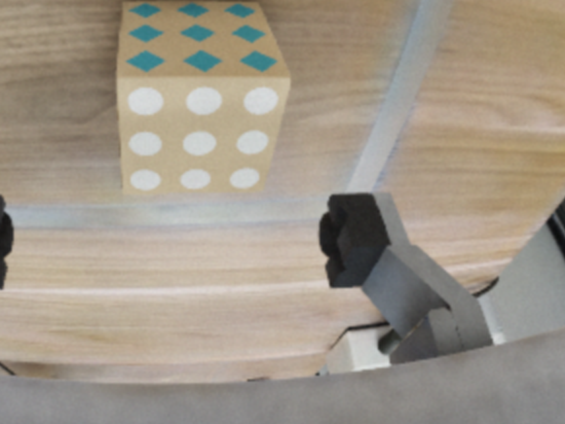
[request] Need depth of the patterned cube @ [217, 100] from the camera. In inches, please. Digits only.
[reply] 5.9
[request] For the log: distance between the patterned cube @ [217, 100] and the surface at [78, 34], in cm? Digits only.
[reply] 7.8
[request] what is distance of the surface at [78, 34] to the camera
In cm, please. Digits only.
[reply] 17.5
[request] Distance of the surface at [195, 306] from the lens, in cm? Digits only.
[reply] 38.4
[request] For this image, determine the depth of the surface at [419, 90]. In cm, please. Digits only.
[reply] 24.3
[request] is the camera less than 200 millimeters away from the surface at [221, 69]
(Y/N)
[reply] Y
